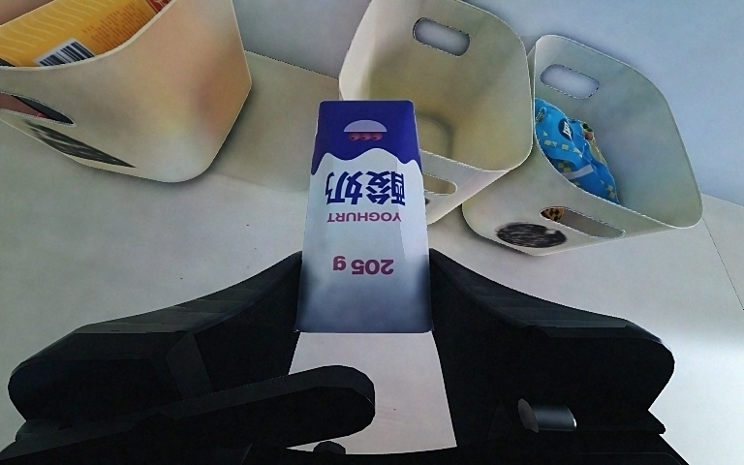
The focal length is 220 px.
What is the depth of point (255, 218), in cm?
26.9
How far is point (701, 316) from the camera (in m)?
0.343
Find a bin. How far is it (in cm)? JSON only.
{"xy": [163, 116], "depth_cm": 19.6}
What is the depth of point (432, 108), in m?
0.374
